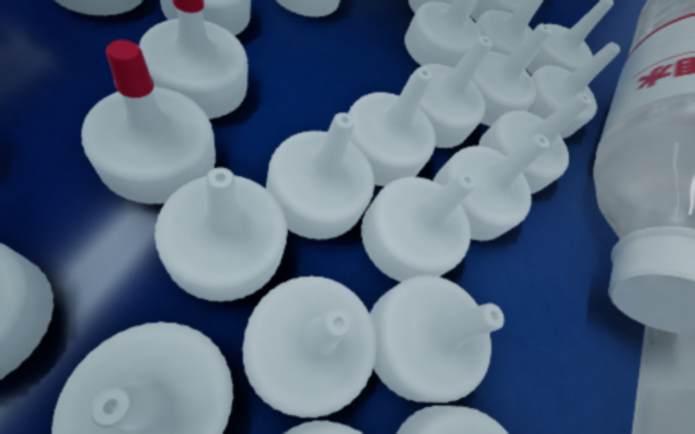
Operator: Give me the depth of the white spout cap at pixel (230, 244). Give it in metres.
Robot: Around 0.089 m
Operator: i need the depth for the red-tipped white cap at pixel (128, 148)
Give it in metres.
Robot: Around 0.094 m
Operator: Which one's further back, the point at (464, 280) or the point at (35, 357)?
Robot: The point at (464, 280)
Operator: is the bare cap at pixel (410, 231) further away than 0.2 m from cam
Yes or no?
Robot: No
Operator: Along the viewing direction, how far away is the point at (414, 385)? Give it in metres.
Robot: Around 0.089 m
Operator: Estimate, in the real 3D scene, the distance from the white spout cap at pixel (230, 244) to the point at (387, 206). Give it in metres.
Robot: Around 0.047 m
Operator: The point at (395, 22): more than 0.11 m from the lens or not? Yes or no?
Robot: Yes
